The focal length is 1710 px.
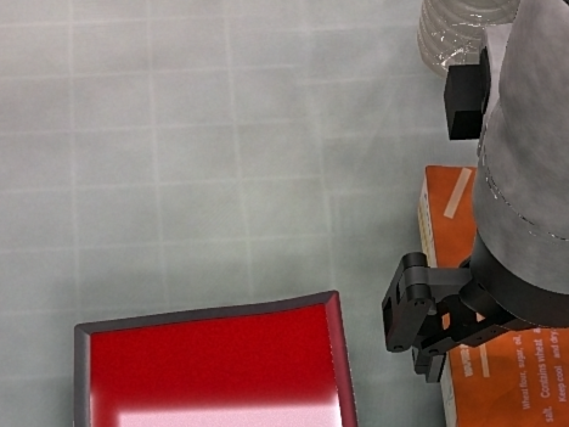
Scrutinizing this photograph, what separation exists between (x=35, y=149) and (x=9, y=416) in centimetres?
16.6

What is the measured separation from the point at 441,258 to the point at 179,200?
161 millimetres

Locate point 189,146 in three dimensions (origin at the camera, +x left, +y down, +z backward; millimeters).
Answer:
(55, -39, -990)

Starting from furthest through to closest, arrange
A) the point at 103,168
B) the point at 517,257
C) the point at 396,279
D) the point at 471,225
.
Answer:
the point at 103,168 → the point at 471,225 → the point at 396,279 → the point at 517,257

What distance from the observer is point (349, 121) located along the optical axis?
100.2cm

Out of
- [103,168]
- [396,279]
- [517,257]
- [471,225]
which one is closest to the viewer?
[517,257]

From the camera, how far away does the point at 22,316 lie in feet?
3.064

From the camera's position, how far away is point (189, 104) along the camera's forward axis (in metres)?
1.005

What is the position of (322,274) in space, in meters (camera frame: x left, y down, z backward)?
(-0.021, 0.034, -0.952)

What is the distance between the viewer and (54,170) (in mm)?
980

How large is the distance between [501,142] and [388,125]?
1.029 feet

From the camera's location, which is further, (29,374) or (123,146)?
(123,146)

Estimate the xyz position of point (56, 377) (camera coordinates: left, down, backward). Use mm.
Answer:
(122, 88, -917)

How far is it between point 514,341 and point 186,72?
10.54 inches

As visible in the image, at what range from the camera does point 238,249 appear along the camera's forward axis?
958mm

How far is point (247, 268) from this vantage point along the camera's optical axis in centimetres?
95.2

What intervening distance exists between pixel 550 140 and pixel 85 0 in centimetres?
46.8

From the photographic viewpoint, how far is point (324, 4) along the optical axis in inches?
41.05

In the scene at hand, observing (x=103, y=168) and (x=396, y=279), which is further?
(x=103, y=168)

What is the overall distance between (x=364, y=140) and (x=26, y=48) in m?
0.209

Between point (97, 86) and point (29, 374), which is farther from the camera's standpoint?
point (97, 86)

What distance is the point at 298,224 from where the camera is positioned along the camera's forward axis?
3.172ft

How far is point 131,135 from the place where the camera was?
0.993 metres
